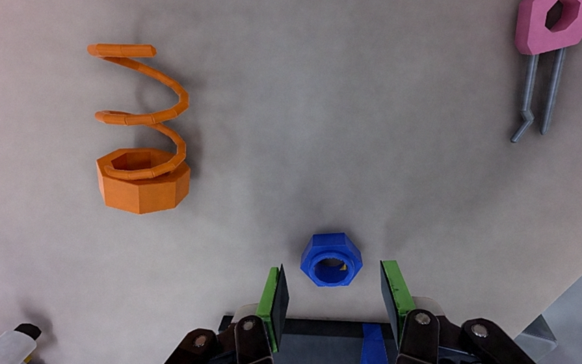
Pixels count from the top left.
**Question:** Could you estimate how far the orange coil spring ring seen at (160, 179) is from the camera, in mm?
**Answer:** roughly 125 millimetres

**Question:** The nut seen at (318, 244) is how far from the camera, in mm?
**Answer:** roughly 155 millimetres

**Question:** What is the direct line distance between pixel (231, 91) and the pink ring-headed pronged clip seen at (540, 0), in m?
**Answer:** roughly 0.129 metres

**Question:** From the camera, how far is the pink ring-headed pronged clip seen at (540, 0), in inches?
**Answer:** roughly 3.7 inches

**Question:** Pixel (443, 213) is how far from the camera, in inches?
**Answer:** roughly 5.8 inches

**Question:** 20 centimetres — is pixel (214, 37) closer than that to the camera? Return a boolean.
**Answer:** true

